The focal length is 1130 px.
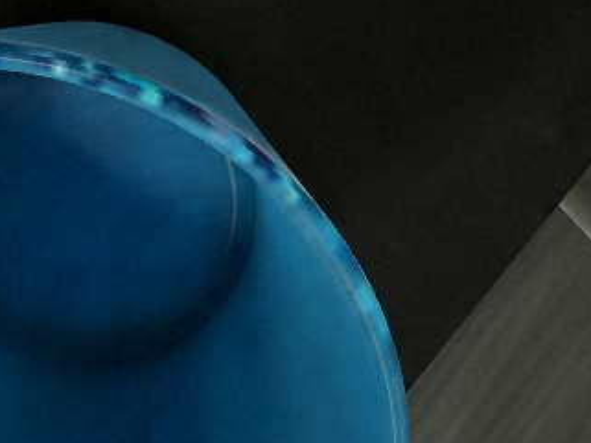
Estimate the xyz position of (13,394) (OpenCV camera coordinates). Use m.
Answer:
(-0.043, 0.026, 0.170)

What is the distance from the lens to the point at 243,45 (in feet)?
0.568

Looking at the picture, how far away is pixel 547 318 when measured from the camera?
1.266m

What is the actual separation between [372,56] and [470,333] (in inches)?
43.93

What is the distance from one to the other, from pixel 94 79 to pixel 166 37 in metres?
0.084

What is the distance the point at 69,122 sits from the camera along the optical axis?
0.170 m

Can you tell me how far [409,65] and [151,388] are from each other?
6.4cm

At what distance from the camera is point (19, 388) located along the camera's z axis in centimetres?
17.2

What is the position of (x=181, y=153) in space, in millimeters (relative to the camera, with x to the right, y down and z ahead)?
(-18, -11, 173)

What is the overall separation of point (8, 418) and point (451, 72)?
8.6 centimetres

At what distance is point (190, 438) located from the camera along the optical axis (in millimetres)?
157

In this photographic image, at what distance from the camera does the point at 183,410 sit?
0.164 meters

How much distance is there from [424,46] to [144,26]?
0.043 metres

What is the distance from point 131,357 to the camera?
18.2 centimetres

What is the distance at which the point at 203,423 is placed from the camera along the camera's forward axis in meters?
0.158

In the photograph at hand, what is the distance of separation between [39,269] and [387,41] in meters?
0.066

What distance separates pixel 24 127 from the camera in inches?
6.70

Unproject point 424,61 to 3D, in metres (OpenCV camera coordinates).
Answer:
(0.020, -0.025, 0.176)
